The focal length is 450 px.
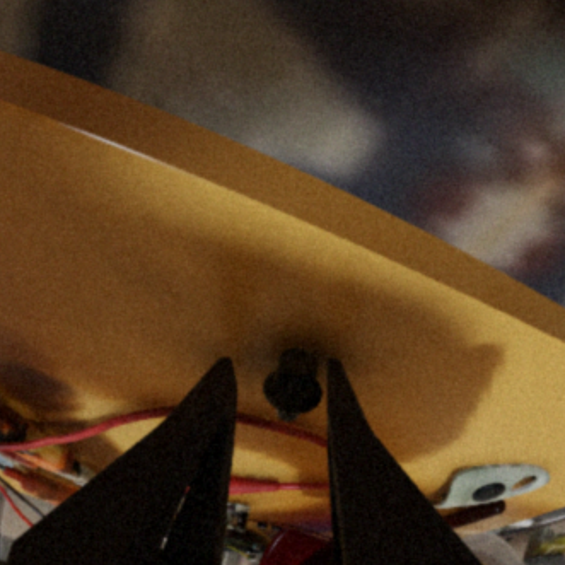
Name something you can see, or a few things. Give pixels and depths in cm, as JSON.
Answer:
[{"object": "white plastic plate", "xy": [509, 475], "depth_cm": 18.2}, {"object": "black knob", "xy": [289, 400], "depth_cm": 11.2}]

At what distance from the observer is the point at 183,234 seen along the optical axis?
90mm

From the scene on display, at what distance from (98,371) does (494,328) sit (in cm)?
12.1

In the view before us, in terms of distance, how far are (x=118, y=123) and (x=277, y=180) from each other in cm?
3.3

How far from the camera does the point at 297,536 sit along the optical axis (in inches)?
12.31

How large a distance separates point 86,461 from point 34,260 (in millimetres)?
181

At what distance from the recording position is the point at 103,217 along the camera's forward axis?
0.088 m

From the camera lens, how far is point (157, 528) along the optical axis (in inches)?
2.57

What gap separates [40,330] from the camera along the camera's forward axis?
12.5cm

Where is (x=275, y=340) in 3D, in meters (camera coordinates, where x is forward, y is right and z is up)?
(0.115, -0.002, -0.015)

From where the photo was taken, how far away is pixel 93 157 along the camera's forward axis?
0.077 meters

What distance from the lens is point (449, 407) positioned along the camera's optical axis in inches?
5.42

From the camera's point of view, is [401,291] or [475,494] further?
[475,494]

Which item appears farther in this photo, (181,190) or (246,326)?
(246,326)

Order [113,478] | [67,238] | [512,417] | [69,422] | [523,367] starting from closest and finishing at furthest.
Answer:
[113,478]
[67,238]
[523,367]
[512,417]
[69,422]

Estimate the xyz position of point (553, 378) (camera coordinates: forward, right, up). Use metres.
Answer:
(0.120, 0.084, -0.030)

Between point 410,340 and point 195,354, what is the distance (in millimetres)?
59

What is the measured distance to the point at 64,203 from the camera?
8.6 centimetres
